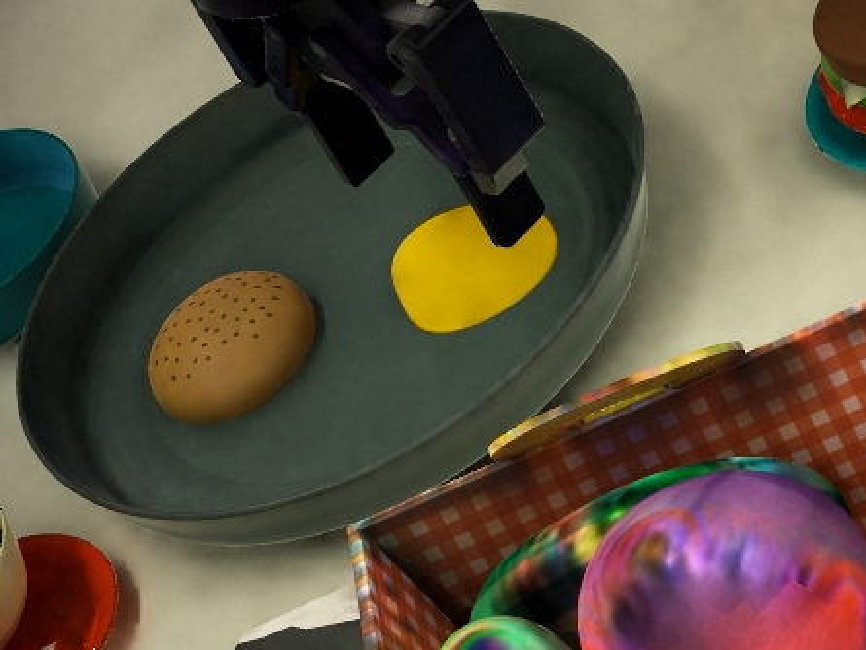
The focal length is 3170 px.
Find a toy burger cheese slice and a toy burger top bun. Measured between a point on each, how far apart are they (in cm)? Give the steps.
Toy burger cheese slice: at (444, 285), depth ≈ 113.8 cm
Toy burger top bun: at (205, 347), depth ≈ 113.6 cm
Gap in the image plane ≈ 8.9 cm
Depth gap = 113.8 - 113.6 = 0.2 cm
Total distance = √(gap in the image plane² + depth gap²) = √(8.9² + 0.2²) = 8.9 cm
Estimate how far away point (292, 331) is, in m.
1.137
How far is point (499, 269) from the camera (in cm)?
113.2
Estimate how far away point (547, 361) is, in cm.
105.7
